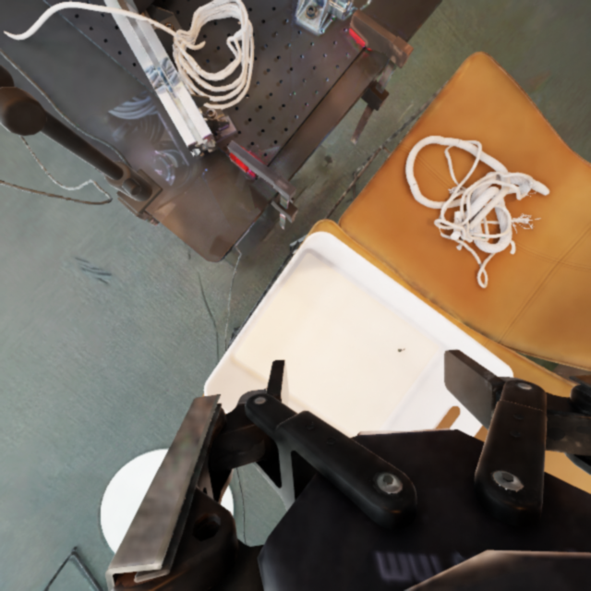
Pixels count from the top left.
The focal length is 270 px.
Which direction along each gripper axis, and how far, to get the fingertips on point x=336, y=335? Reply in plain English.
In gripper coordinates, the offset from the fingertips to point x=336, y=335 is 30 millimeters right, 112 millimeters down and 368 millimeters forward.
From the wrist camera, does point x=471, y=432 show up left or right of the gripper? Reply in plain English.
Going by the photo, right.
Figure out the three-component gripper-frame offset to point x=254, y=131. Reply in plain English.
To get to point x=254, y=131: 113 millimeters left, 237 millimeters up and 305 millimeters forward.
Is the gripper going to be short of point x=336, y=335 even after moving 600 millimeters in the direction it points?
No.
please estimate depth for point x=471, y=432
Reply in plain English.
Somewhere near 420 millimeters.
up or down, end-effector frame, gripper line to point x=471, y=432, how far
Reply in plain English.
Point x=471, y=432 is 217 millimeters down.
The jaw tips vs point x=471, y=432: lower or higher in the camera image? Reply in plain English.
In the camera image, the jaw tips appear higher than point x=471, y=432.
